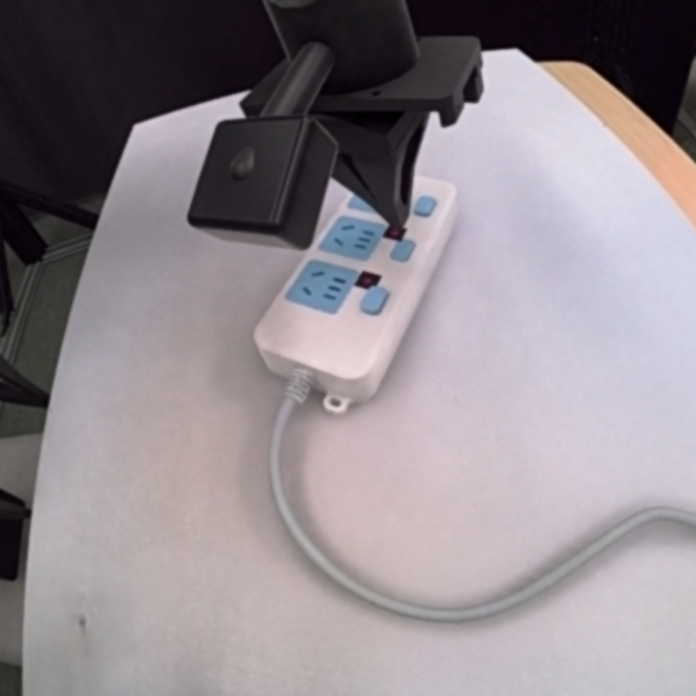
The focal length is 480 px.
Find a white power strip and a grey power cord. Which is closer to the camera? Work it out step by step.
White power strip: pixel (358, 268), depth ≈ 27.0 cm
Grey power cord: pixel (555, 576), depth ≈ 16.7 cm
Comparison: 16.7 < 27.0
Answer: grey power cord
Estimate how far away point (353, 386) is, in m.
0.238
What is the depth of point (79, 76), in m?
1.215
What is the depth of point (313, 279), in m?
0.272
